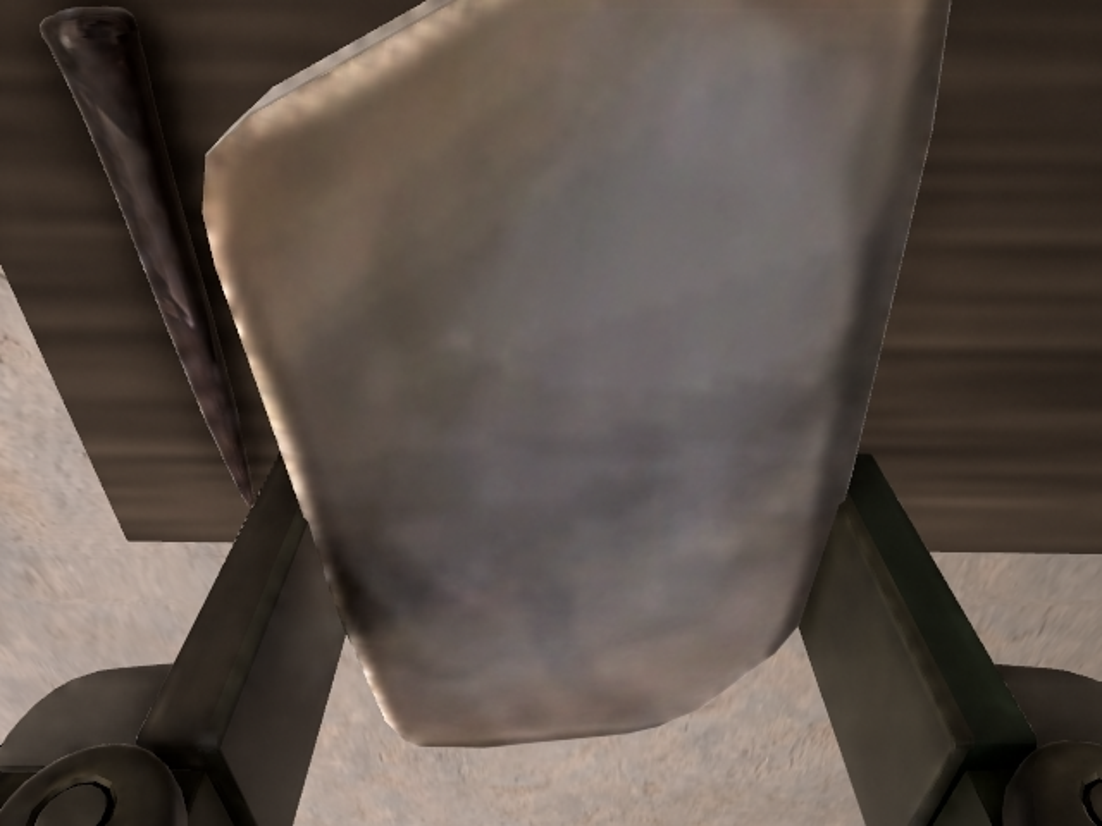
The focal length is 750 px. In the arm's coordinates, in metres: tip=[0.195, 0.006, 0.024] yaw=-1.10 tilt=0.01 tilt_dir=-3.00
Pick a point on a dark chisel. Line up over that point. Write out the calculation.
Dark chisel: at (171, 267)
Spot straight below the gripper: (567, 289)
Gap right in the picture ≈ -0.072 m
Gap up in the picture ≈ 0.007 m
Picture right, in the arm's axes = (cos(yaw), sin(yaw)) = (cos(-1.10), sin(-1.10)) = (0.454, -0.891)
Picture up, in the arm's axes = (-sin(yaw), cos(yaw)) = (0.891, 0.454)
Move = gap right × picture right + gap up × picture up = -0.072 × (0.454, -0.891) + 0.007 × (0.891, 0.454) = (-0.026, 0.067) m
New position = tip + move = (0.195, 0.006) + (-0.026, 0.067) = (0.169, 0.073) m
Distance to move = √((-0.026)² + 0.067²) = 0.072 m
Lined up before the move (within 0.02 m)? 0.072 ≥ 0.02, so no
